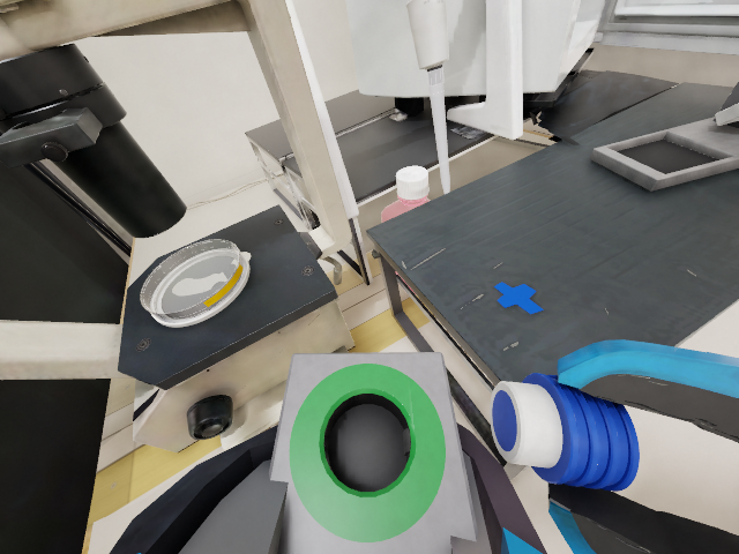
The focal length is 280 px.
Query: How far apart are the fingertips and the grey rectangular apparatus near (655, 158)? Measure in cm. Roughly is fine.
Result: 44 cm.
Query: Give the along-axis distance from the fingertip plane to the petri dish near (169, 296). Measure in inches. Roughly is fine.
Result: 6 in.
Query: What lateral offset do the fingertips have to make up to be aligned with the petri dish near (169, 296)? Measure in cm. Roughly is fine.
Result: Left 18 cm.
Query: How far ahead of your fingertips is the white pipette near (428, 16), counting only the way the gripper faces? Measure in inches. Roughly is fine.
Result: 7 in.
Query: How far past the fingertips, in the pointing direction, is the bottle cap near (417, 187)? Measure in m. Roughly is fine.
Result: 0.24 m.
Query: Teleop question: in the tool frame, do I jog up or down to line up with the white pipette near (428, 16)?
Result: Up.
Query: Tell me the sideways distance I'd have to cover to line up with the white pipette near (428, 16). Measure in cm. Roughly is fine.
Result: Right 6 cm.
